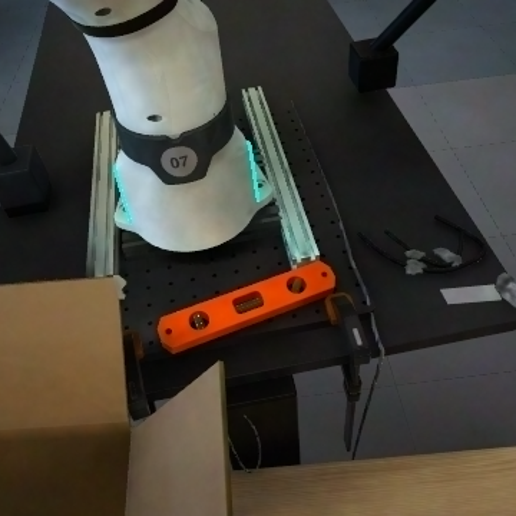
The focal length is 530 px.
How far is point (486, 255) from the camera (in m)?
0.612
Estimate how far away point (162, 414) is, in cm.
33.0
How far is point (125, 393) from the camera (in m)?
0.360
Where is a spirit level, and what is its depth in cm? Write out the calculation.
Location: (313, 278)
Opposite edges: (160, 338), (333, 273)
Size in the image = √((333 − 160)² + (338 − 273)²) = 185 px
Actual size ≈ 19.3 cm
Depth = focal length × actual size ÷ size in the image = 530 × 19.3 ÷ 185 = 55.3 cm
